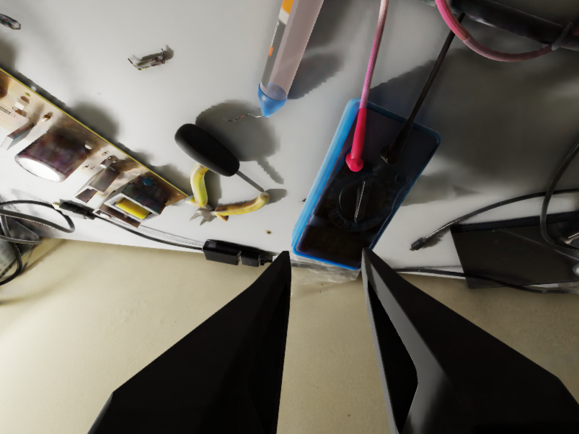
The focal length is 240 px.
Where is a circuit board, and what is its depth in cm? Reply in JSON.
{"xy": [55, 135], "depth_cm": 21.3}
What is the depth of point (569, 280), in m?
0.323
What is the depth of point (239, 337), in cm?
5.4
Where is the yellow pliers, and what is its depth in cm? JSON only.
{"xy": [195, 181], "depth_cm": 23.7}
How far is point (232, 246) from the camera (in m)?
0.366
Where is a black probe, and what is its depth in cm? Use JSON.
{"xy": [546, 32], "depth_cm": 12.0}
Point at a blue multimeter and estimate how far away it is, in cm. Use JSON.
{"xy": [375, 145], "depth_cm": 15.6}
